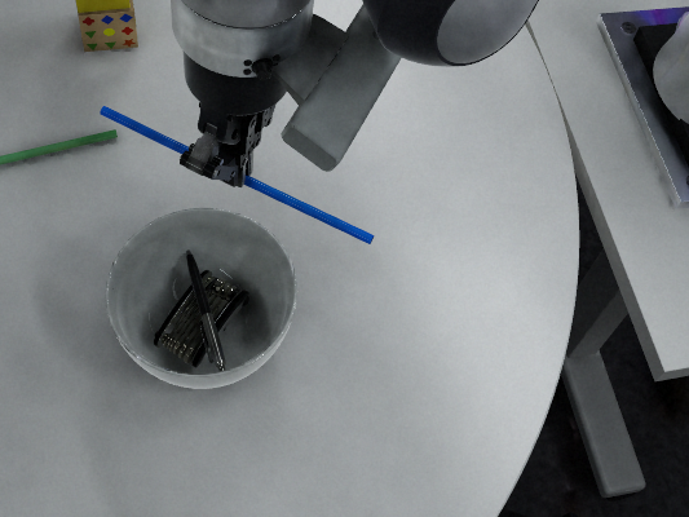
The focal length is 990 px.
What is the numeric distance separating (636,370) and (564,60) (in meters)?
0.809

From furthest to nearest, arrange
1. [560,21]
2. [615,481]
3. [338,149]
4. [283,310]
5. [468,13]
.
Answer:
[615,481] > [560,21] > [283,310] > [338,149] > [468,13]

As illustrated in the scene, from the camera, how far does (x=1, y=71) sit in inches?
38.53

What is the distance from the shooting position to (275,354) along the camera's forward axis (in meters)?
0.862

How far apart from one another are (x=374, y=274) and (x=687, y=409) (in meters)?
0.982

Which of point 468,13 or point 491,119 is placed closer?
point 468,13

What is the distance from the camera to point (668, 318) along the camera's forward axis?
0.920 m

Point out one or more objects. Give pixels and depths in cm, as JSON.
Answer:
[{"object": "green stick", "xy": [83, 140], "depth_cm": 94.0}, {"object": "blue stick", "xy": [304, 207], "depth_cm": 78.8}, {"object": "patterned cube", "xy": [122, 21], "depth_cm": 97.2}]

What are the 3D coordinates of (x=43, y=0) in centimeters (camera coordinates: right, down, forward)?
(-31.1, -26.7, 102.7)

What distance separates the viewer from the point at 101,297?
87.2 centimetres

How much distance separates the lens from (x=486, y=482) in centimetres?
82.4

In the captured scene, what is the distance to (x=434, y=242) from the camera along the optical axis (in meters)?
0.932

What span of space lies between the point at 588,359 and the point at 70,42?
0.982 meters

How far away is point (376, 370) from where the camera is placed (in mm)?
864

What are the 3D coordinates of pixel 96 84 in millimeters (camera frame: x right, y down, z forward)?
(-246, -172, 982)

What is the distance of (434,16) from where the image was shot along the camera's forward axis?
51.5 centimetres

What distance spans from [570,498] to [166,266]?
3.179 feet

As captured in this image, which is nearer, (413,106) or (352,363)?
(352,363)
